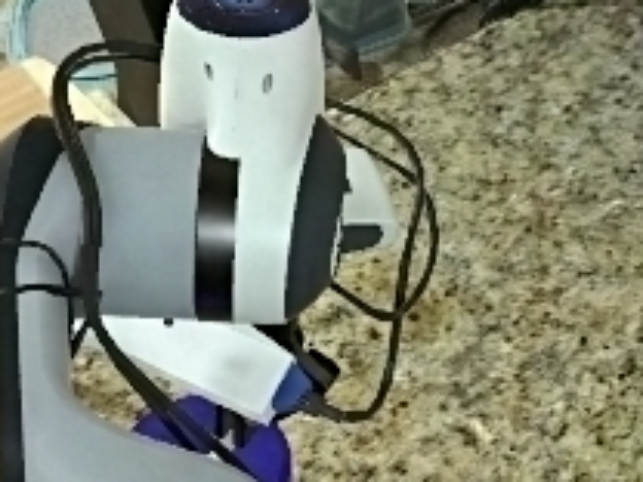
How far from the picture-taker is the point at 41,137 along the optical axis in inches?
38.64

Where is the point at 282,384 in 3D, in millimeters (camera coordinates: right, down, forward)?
(-20, 77, 1073)

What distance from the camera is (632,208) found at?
1692 millimetres

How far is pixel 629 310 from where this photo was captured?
161.7cm

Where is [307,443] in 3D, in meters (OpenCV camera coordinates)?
(-0.010, 0.154, 1.529)

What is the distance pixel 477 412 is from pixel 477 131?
0.307 metres

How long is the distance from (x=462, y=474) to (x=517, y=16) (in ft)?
1.709

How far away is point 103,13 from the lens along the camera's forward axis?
1.790 metres

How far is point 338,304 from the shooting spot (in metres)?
1.620

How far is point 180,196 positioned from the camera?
967 mm

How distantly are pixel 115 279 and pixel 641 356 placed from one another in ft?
2.330

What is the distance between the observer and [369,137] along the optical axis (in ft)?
5.728

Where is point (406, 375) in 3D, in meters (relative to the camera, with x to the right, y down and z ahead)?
(0.067, 0.106, 1.572)

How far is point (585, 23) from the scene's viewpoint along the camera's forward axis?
1.848m

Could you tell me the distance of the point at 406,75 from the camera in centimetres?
179.8
